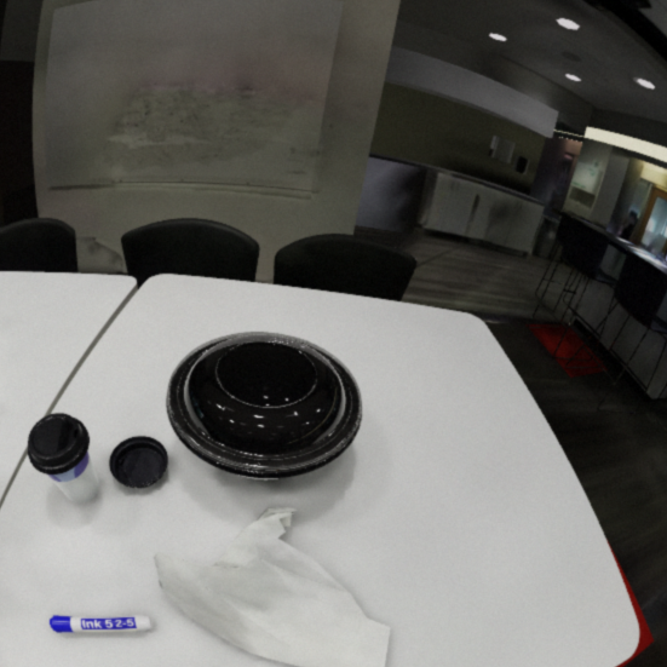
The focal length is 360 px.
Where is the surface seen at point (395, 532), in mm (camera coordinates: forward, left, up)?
(409, -80, -254)

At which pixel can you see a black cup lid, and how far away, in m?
(139,459), 0.420 m

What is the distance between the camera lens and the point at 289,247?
3.287 feet

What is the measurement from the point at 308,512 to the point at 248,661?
0.668 feet

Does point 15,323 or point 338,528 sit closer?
point 338,528

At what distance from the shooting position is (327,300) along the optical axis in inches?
34.67

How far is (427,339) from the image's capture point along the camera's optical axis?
817 mm

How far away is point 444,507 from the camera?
0.449 metres

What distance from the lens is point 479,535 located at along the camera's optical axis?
415mm

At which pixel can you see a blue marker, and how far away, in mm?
[108,624], 224 mm

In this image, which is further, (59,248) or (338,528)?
(59,248)

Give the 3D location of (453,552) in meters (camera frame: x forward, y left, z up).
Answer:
(0.390, -0.158, -0.283)

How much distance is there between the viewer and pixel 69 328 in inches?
24.15

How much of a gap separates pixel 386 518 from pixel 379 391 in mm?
252

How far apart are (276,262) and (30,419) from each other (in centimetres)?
73.1

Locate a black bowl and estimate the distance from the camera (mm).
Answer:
(265,476), 353 mm

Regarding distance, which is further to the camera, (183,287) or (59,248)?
(59,248)

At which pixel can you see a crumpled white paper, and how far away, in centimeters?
[262, 587], 29.6 centimeters

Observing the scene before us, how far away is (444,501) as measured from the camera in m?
0.458

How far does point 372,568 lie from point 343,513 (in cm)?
8.3

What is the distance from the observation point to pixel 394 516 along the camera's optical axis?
0.429 metres
